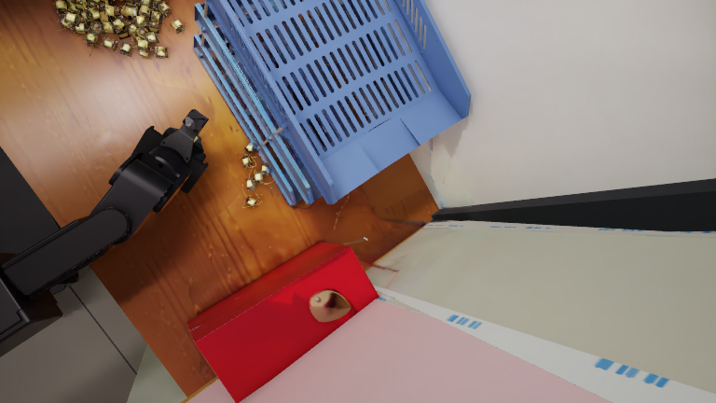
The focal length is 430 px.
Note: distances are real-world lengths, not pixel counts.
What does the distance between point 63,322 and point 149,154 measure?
40.53 inches

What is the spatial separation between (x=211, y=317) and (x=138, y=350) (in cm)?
88.6

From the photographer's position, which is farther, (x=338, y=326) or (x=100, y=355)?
(x=100, y=355)

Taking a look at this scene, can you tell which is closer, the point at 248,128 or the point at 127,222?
the point at 127,222

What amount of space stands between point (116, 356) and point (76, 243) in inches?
40.15

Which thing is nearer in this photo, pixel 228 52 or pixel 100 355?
pixel 228 52

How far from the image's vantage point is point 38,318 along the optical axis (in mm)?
534

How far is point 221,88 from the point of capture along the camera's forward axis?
2.530 feet

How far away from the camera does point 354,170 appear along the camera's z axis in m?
0.607

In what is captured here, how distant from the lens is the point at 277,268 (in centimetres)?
80.2

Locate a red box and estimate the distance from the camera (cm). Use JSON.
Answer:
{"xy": [241, 349], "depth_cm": 63.1}

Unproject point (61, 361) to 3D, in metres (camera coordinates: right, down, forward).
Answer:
(-0.910, 0.492, 1.308)

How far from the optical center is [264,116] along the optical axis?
0.631 meters

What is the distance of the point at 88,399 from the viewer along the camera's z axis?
52.43 inches

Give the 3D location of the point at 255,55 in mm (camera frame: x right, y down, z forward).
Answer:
(-124, -177, 516)

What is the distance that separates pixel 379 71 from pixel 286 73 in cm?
14.2

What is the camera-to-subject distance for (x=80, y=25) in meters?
0.685

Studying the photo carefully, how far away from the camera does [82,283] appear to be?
1.329 meters
